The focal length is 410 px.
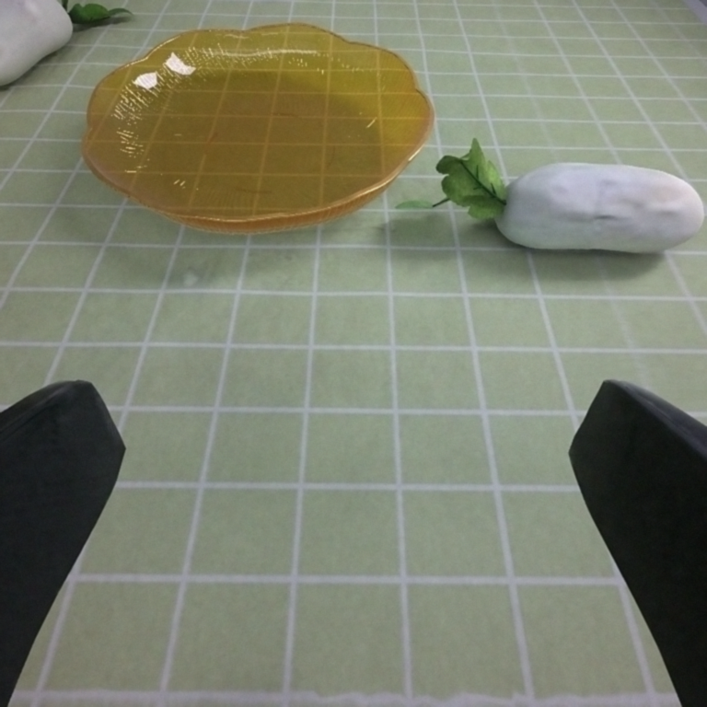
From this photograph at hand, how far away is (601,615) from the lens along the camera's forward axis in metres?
0.174

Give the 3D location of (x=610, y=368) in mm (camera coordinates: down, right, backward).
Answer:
(9, 146, -235)

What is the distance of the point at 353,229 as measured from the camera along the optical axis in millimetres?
286

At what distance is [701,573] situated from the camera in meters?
0.056

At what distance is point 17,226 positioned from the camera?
0.286 m

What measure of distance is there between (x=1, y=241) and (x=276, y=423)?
0.236 metres

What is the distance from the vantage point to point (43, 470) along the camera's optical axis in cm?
6.5

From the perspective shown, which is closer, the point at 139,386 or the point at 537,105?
the point at 139,386

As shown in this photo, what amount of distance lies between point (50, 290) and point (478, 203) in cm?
26.9

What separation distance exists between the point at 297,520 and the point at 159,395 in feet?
0.331

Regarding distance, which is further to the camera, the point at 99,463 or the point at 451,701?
the point at 451,701

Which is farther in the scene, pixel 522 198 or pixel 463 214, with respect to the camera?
pixel 463 214

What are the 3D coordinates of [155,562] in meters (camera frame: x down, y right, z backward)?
(0.092, -0.087, -0.182)

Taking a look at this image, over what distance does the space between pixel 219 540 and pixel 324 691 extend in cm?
7.3

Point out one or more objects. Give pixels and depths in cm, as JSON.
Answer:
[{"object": "white radish", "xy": [542, 214], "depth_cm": 24.1}, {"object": "yellow plate", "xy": [312, 105], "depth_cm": 35.8}]

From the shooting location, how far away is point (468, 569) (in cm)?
18.2

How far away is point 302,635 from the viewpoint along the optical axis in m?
0.169

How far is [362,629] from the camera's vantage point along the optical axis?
17.1 cm
